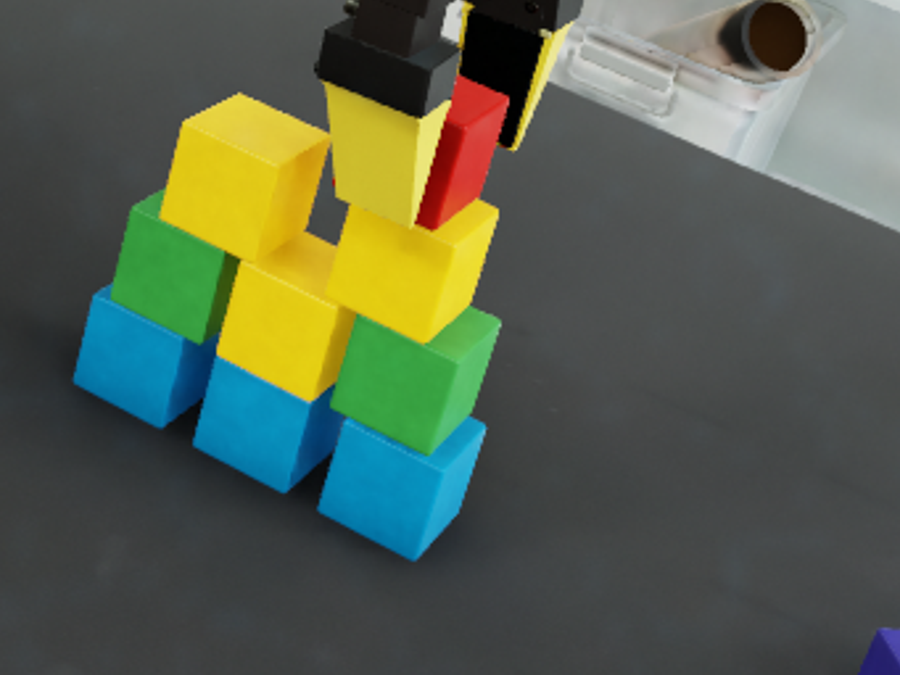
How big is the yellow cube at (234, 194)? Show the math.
Real size ≈ 4.1 cm
Opposite edges: (212, 244), (274, 109)
Size in the image = √((274 − 212)² + (244 − 109)²) = 149 px
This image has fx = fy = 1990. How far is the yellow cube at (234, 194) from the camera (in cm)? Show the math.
Depth = focal length × real size ÷ size in the image = 1990 × 4.1 ÷ 149 = 54.8 cm
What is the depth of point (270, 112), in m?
0.535
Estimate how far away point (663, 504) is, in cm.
57.8
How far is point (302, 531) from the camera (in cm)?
52.0
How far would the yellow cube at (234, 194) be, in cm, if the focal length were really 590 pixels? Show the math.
Depth = focal length × real size ÷ size in the image = 590 × 4.1 ÷ 149 = 16.2 cm
